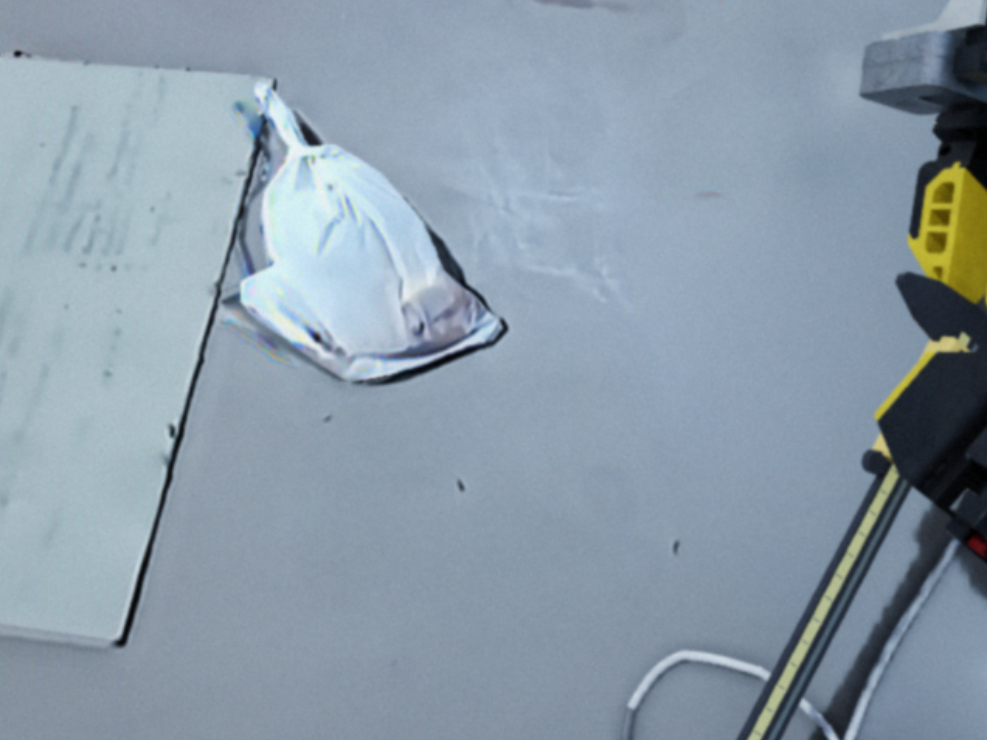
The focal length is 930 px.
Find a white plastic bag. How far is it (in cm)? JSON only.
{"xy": [343, 300], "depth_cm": 50.7}
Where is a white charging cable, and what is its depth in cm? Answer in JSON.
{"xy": [849, 736], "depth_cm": 43.1}
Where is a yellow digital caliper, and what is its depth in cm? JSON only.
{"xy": [810, 655], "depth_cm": 37.9}
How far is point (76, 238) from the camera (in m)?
0.555
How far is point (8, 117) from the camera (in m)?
0.596
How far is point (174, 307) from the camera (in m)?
0.534
